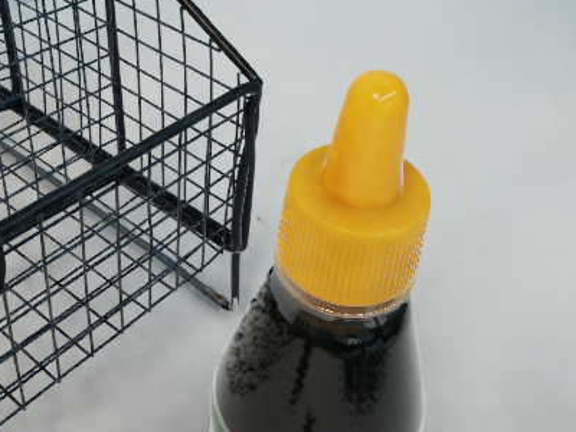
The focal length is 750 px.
Want to know: pixel (333, 166) or the black wire rack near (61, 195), nearer the gripper tips?
=> Pixel (333, 166).
